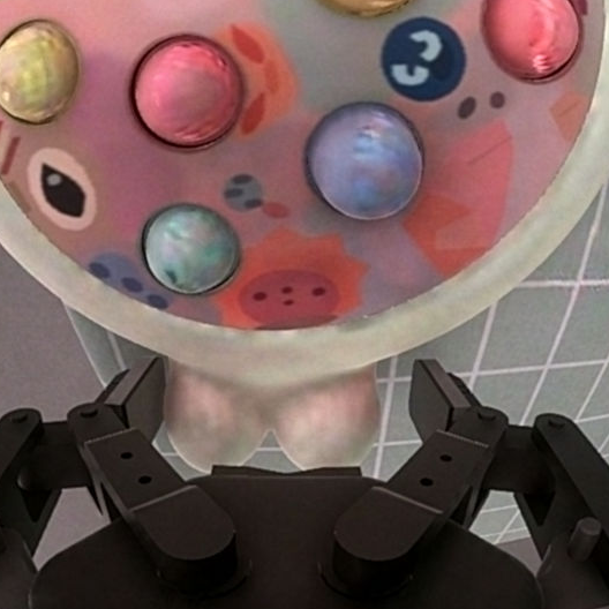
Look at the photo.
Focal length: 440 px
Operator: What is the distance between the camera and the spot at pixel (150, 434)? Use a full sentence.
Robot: The distance from the camera to the spot at pixel (150, 434) comes out to 12.7 centimetres.
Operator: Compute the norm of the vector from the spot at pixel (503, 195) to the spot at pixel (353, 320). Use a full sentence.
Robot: The spot at pixel (353, 320) lies at a distance from the spot at pixel (503, 195) of about 4.6 centimetres.
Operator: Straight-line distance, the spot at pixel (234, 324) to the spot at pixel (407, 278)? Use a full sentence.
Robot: Going straight from the spot at pixel (234, 324) to the spot at pixel (407, 278) covers 4.3 centimetres.
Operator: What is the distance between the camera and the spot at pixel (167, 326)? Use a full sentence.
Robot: The photo places the spot at pixel (167, 326) at a depth of 10.8 centimetres.
